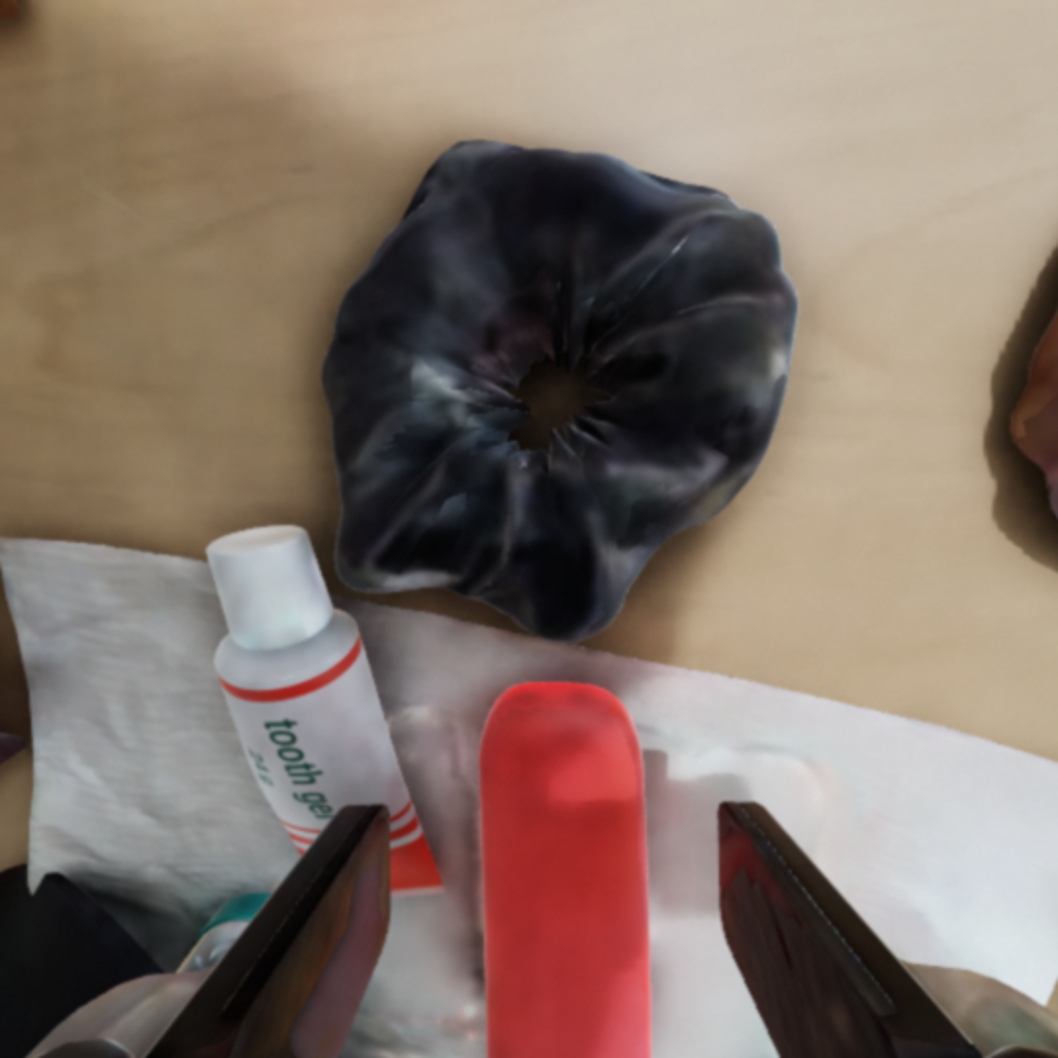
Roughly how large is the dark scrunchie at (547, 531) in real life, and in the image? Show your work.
True size ≈ 8.4 cm
Edges: (494, 607), (611, 156)
Apparent size = √((611 - 494)² + (607 - 156)²) = 466 px
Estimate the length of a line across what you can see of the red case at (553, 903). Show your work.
True size ≈ 3.7 cm
Edges: (484, 905), (648, 901)
Apparent size = √((648 - 484)² + (905 - 901)²) = 164 px
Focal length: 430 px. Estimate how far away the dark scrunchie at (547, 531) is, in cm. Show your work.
Depth = focal length × true size / apparent size = 430 × 8.4 / 466 = 7.8 cm
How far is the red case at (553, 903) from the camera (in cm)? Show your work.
Depth = focal length × true size / apparent size = 430 × 3.7 / 164 = 9.7 cm
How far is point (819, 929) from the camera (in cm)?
4.4
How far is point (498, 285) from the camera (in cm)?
7.9
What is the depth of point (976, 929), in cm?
11.5
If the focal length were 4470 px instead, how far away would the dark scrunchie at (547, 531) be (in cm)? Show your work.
Depth = focal length × true size / apparent size = 4470 × 8.4 / 466 = 80.6 cm
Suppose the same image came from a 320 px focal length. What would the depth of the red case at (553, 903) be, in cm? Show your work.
Depth = focal length × true size / apparent size = 320 × 3.7 / 164 = 7.2 cm
